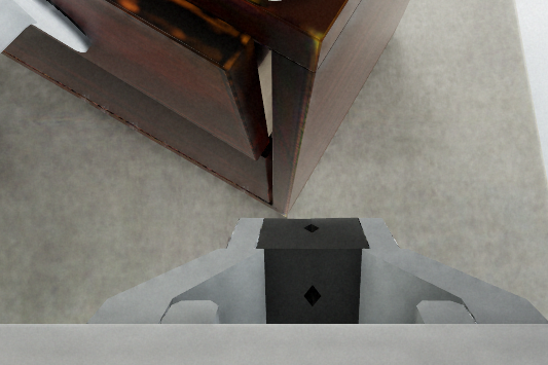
the surface at (41, 17) sideways correction (mm) = left by 80
the surface at (482, 147) lateral offset relative to the gripper (mm) = right by 139
the surface at (477, 263) L/R of the fingertips = right
gripper line to the surface at (477, 263), vertical (wrist cam) (mm) = down by 96
